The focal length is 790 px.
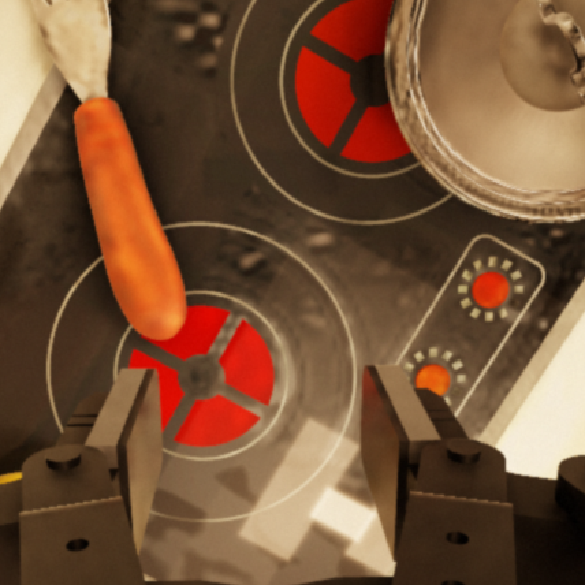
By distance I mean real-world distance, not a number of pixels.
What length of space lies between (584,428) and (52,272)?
0.642 feet

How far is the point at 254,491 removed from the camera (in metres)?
0.280

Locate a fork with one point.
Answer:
(69, 30)

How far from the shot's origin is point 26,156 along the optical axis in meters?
0.260

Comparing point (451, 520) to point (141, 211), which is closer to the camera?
point (451, 520)

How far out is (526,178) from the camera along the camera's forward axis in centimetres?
23.8

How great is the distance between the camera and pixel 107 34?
0.251 meters

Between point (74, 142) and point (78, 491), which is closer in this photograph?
point (78, 491)

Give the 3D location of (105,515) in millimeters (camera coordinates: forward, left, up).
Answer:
(89, 22, -26)

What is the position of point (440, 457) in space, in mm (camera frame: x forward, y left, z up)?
(114, -22, -24)

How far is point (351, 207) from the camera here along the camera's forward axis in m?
0.266

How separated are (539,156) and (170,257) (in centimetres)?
11.7

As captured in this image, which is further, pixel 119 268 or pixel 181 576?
pixel 181 576

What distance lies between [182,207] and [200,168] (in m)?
0.014

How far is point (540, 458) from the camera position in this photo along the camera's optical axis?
0.285 meters

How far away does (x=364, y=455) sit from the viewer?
0.517 feet

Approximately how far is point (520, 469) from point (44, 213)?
0.625ft

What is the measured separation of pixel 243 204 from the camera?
10.42 inches
